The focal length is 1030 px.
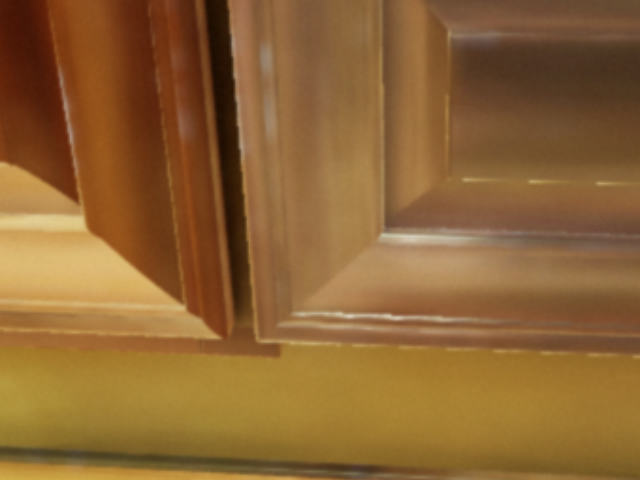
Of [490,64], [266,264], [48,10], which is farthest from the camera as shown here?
[266,264]

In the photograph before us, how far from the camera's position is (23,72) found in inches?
17.95

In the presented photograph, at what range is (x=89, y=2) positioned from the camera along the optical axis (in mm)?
428

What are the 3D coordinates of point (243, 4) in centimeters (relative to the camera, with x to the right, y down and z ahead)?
(-3.1, -9.6, 41.9)

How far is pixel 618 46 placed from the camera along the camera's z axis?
40.4cm

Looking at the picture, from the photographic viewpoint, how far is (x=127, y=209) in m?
0.47

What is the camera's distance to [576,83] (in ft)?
1.36

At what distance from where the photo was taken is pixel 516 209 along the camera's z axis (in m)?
0.46

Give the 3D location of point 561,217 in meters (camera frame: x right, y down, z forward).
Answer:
(0.108, -0.010, 0.455)

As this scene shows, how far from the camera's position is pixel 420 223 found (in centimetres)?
46.8

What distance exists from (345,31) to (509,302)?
0.15m

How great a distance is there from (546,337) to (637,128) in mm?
111

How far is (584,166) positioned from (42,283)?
259 mm

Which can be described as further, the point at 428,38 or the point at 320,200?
the point at 320,200

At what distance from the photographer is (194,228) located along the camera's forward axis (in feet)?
1.55

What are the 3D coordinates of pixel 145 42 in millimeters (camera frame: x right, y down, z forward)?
(-72, -83, 434)

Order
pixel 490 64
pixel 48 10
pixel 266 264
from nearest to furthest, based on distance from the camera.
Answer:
pixel 490 64
pixel 48 10
pixel 266 264

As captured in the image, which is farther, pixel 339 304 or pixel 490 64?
pixel 339 304

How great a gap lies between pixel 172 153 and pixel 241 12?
0.07 metres

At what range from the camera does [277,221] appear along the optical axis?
46.5 centimetres

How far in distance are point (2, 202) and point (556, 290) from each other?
26.1 cm

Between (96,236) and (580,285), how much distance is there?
22.3 centimetres

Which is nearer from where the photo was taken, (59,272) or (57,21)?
(57,21)
